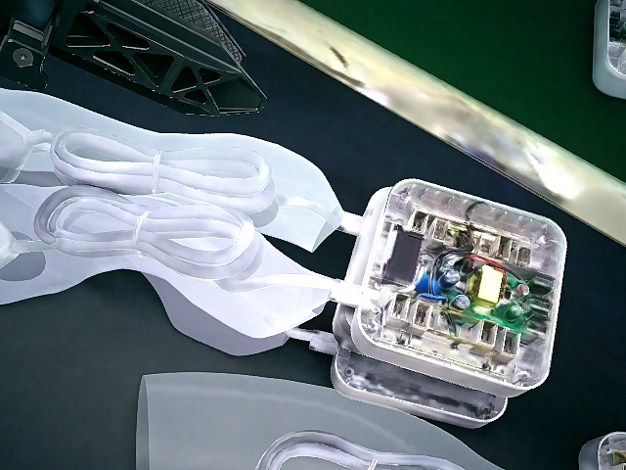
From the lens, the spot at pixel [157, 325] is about 43.7 centimetres away.
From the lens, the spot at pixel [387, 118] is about 51.6 centimetres away.
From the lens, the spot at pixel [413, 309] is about 37.8 centimetres away.
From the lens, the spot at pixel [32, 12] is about 21.7 centimetres away.
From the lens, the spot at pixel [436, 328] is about 37.8 centimetres away.
